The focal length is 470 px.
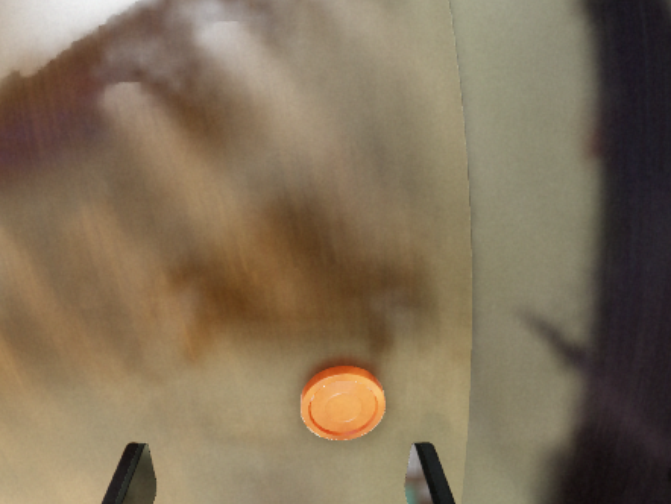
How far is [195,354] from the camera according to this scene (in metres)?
0.159

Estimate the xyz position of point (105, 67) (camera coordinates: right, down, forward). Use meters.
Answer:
(-0.069, -0.058, 0.126)

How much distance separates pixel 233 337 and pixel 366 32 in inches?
4.25

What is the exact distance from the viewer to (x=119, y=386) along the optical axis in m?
0.161

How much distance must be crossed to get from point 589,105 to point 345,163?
0.290 feet

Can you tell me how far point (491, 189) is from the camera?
14.8 centimetres

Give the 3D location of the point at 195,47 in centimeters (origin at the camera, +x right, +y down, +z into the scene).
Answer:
(-4.0, -6.1, 12.7)

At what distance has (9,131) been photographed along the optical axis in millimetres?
128

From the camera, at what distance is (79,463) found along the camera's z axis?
0.565ft

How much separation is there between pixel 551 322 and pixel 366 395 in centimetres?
7.6

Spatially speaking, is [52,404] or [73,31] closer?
[73,31]

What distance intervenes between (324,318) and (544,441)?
0.120m

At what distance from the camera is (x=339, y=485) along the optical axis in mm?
183

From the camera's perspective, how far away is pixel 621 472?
20.6 cm

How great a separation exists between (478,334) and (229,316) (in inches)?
3.47

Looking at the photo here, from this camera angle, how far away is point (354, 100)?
0.137 m

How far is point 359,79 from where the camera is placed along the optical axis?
0.135 metres

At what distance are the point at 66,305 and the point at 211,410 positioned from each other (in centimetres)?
6.7

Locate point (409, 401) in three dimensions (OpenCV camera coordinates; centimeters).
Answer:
(2.8, 5.6, 17.1)

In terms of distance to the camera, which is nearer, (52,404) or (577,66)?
(577,66)
